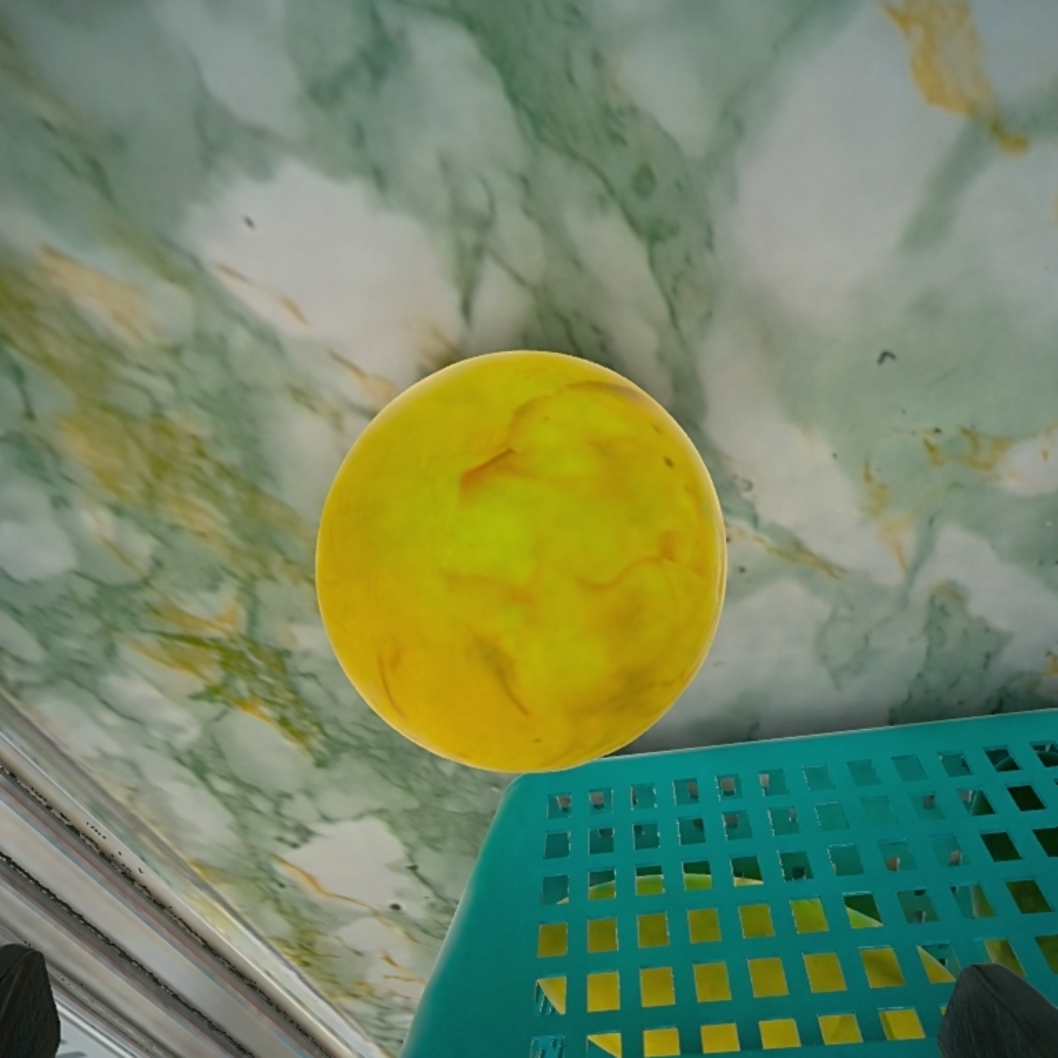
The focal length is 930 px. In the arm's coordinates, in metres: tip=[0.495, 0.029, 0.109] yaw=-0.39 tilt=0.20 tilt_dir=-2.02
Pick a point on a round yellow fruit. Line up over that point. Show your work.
Round yellow fruit: pixel (572, 517)
Spot straight below the gripper: (519, 671)
Error right in the image: about 0.007 m
Error up in the image: about 0.019 m
Image right, in the arm's axes = (cos(yaw), sin(yaw)) = (cos(-0.39), sin(-0.39)) = (0.925, -0.380)
Image up, in the arm's axes = (-sin(yaw), cos(yaw)) = (0.380, 0.925)
Move = error right * image right + error up * image up = 0.007 * (0.925, -0.380) + 0.019 * (0.380, 0.925) = (0.014, 0.015) m
New position = tip + move = (0.495, 0.029) + (0.014, 0.015) = (0.509, 0.044) m
Distance to move = sqrt(0.014^2 + 0.015^2) = 0.021 m
Lined up already (within 0.02 m)? 0.021 >= 0.02, so no
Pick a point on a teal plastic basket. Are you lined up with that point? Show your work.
Teal plastic basket: pixel (489, 978)
Spot straight below the gripper: (519, 671)
Error right in the image: about -0.005 m
Error up in the image: about -0.091 m
Image right, in the arm's axes = (cos(yaw), sin(yaw)) = (cos(-0.39), sin(-0.39)) = (0.925, -0.380)
Image up, in the arm's axes = (-sin(yaw), cos(yaw)) = (0.380, 0.925)
Move = error right * image right + error up * image up = -0.005 * (0.925, -0.380) + (-0.091) * (0.380, 0.925) = (-0.039, -0.082) m
New position = tip + move = (0.495, 0.029) + (-0.039, -0.082) = (0.456, -0.053) m
Distance to move = sqrt((-0.039)^2 + (-0.082)^2) = 0.091 m
Lined up (within 0.02 m)? 0.091 >= 0.02, so no
